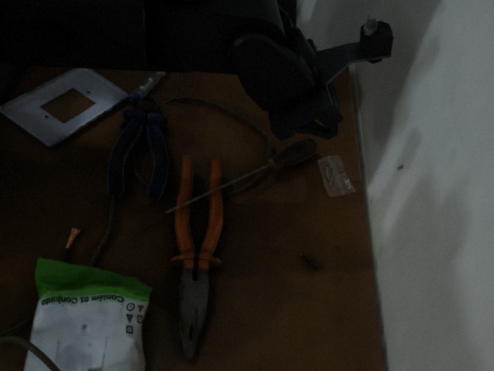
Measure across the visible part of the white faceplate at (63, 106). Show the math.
Actual size ≈ 12.1 cm
Edges: (22, 128), (111, 81)
Size in pixels = √((111 − 22)² + (128 − 81)²) = 101 px
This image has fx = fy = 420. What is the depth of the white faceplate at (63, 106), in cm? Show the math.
Distance from the camera = focal length × actual size ÷ size in pixels = 420 × 12.1 ÷ 101 = 50.3 cm
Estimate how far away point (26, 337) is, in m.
0.36
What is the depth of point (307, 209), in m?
0.51
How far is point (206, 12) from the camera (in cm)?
31.4
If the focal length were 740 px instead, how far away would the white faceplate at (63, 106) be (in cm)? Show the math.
Distance from the camera = focal length × actual size ÷ size in pixels = 740 × 12.1 ÷ 101 = 88.7 cm
